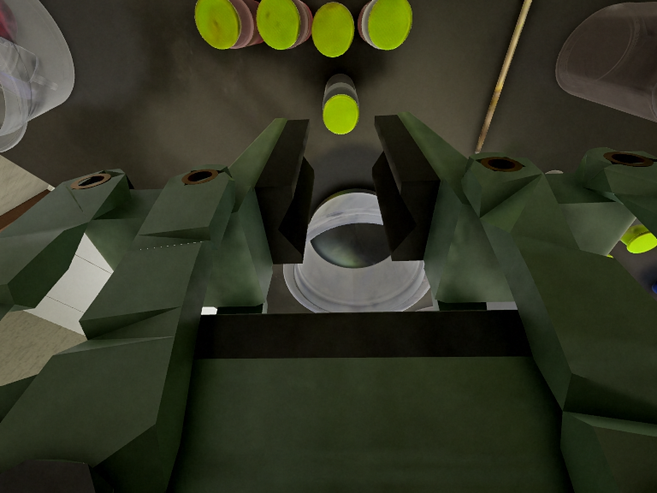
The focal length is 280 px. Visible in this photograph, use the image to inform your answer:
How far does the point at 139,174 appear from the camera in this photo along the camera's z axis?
0.209 metres

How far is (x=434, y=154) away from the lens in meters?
0.062

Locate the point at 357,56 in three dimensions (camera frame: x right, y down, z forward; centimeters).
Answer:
(1.7, -11.0, 15.8)

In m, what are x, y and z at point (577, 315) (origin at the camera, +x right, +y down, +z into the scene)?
(0.020, 0.006, 0.022)

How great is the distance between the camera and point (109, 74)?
0.550ft

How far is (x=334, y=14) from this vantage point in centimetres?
10.2

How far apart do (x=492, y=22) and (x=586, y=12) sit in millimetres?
47

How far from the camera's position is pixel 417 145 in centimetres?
6.9

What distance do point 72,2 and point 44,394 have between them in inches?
8.77

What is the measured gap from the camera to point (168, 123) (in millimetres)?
185

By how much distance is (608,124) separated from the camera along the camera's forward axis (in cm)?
17.8

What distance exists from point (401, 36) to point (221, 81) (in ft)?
0.376

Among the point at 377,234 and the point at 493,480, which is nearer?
the point at 493,480

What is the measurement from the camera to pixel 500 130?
18.2cm

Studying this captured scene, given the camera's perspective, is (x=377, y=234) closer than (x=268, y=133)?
No

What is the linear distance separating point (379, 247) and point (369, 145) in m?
0.086

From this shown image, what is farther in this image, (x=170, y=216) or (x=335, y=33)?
(x=335, y=33)

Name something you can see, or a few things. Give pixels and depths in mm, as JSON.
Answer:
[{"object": "wooden skewer", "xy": [523, 18], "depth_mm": 143}]
